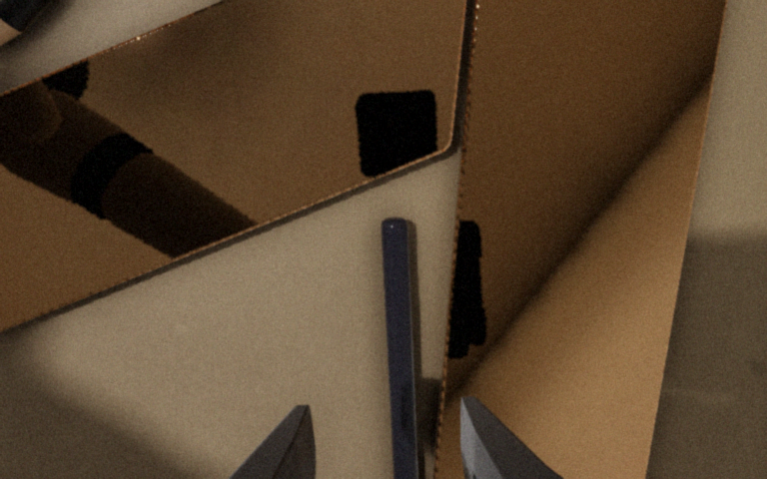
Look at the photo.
- Measure how far the dark blue pencil @ (402, 416) is from the gripper's fingertips.
[a] 7.2 centimeters
[b] 1.5 centimeters
[c] 4.3 centimeters
[d] 2.6 centimeters
- c
- Distance the end effector must still advance to draw even with the surface at (333, 478)?
[a] 13.9 centimeters
[b] 3.5 centimeters
[c] 5.5 centimeters
[d] 8.8 centimeters
- b
- How far from the tips of my gripper is the surface at (393, 173)?
[a] 6.6 centimeters
[b] 3.3 centimeters
- a
- Relative to the TCP, is the surface at (333, 478) off to the right?
[a] No
[b] Yes
- a
- I need the distance from the fingertips to the surface at (60, 335).
[a] 19.2 centimeters
[b] 10.3 centimeters
[c] 5.6 centimeters
[d] 3.0 centimeters
- b
